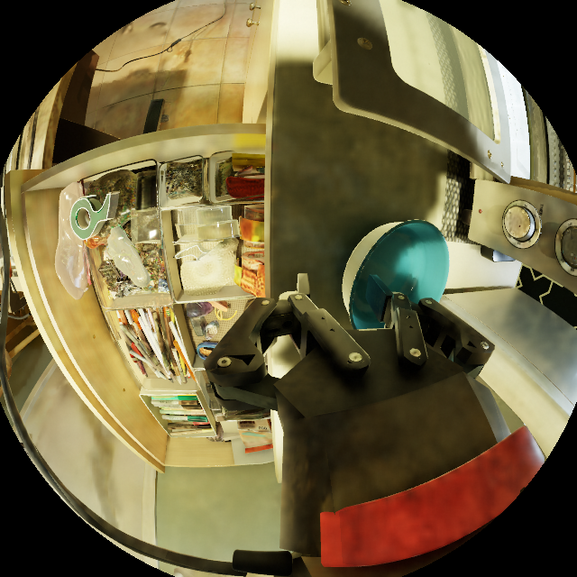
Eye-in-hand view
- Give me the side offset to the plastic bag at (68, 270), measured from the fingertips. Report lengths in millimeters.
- left by 384 mm
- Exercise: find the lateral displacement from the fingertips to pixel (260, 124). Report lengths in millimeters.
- left by 69 mm
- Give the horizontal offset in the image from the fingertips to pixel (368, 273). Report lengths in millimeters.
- right by 35 mm
